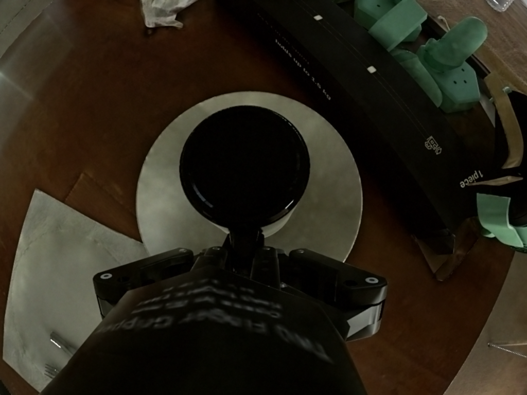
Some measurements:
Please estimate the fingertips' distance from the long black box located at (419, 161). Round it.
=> 17 centimeters
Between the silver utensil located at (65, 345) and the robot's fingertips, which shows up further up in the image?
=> the robot's fingertips
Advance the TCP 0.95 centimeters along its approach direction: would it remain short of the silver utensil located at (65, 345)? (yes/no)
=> yes
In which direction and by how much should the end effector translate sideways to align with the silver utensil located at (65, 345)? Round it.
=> 23 centimeters to the left
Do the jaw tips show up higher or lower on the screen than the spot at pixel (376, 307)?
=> higher
